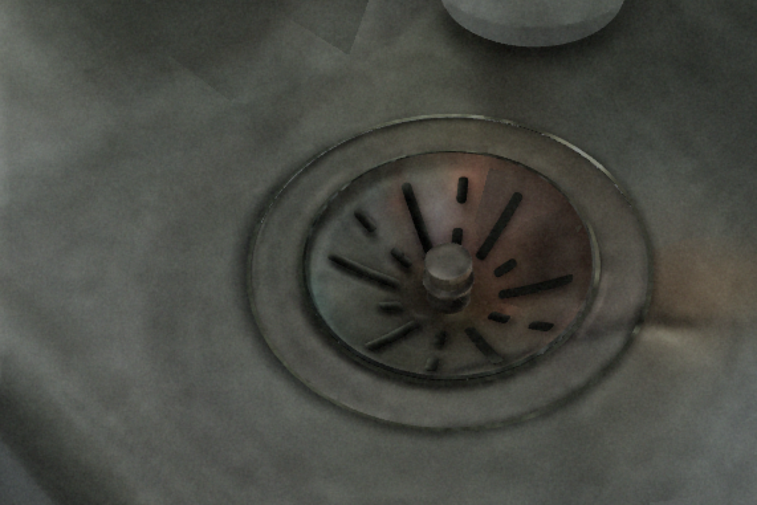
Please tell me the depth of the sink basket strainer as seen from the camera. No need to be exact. 29 centimeters from the camera.
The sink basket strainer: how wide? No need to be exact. roughly 9 centimeters
